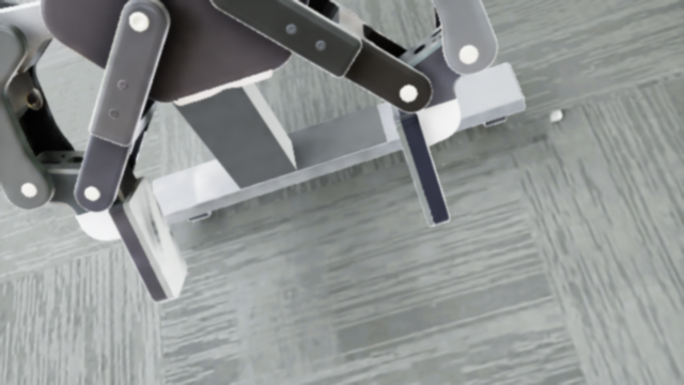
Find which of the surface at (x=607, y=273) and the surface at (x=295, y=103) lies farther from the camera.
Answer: The surface at (x=295, y=103) is further.
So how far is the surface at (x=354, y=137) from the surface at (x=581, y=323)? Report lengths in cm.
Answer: I'd say 44 centimeters.
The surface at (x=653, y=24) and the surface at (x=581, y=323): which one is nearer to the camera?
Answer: That would be the surface at (x=581, y=323).
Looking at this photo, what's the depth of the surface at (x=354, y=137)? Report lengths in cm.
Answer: 120 centimeters.
